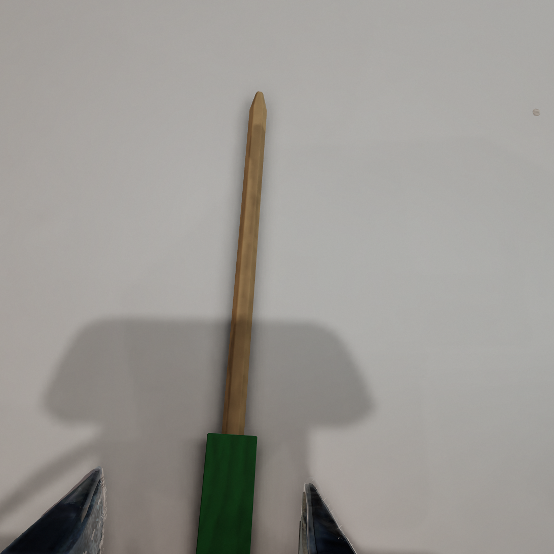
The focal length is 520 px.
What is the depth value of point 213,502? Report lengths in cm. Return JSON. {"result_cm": 11.6}
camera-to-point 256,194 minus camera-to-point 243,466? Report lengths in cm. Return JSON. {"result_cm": 2.9}
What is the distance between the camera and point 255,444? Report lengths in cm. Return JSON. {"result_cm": 12.2}
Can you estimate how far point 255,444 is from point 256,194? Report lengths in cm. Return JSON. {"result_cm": 6.9}
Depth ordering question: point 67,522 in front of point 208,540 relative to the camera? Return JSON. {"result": true}
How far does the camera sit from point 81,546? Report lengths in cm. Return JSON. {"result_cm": 8.6}
